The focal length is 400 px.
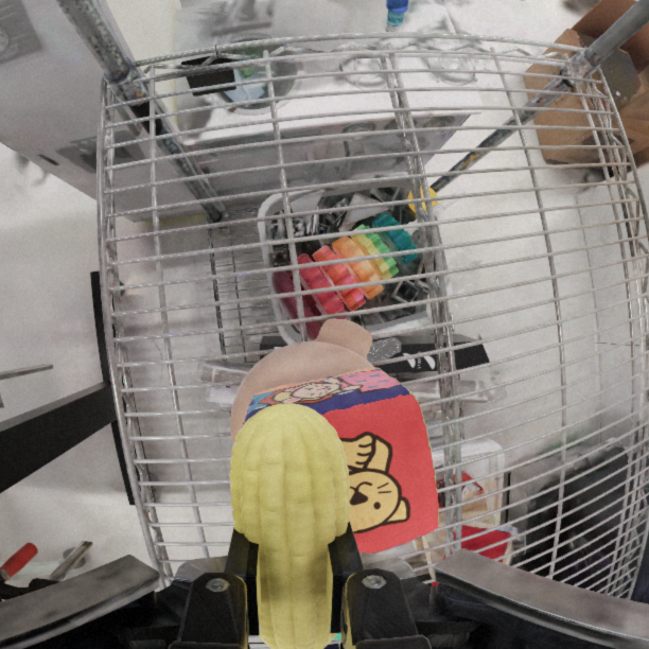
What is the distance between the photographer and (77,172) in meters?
0.562

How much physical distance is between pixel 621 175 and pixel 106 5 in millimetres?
560

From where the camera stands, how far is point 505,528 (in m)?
0.539

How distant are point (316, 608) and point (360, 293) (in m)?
0.598

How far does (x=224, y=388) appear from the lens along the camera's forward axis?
84.1cm

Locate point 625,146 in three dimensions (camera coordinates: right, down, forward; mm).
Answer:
(340, -173, 329)

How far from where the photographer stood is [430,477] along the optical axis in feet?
0.571

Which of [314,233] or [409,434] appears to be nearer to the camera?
[409,434]

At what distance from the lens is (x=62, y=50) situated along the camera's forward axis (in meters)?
0.257

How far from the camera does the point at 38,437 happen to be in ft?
1.662

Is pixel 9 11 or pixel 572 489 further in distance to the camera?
pixel 572 489

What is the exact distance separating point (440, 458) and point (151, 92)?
2.476ft

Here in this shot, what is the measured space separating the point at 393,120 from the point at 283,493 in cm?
64.5

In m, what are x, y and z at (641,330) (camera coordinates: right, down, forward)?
(0.360, 0.025, 0.364)

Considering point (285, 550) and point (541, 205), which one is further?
point (541, 205)

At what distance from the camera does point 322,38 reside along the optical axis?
0.938 ft

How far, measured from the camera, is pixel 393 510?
0.554ft
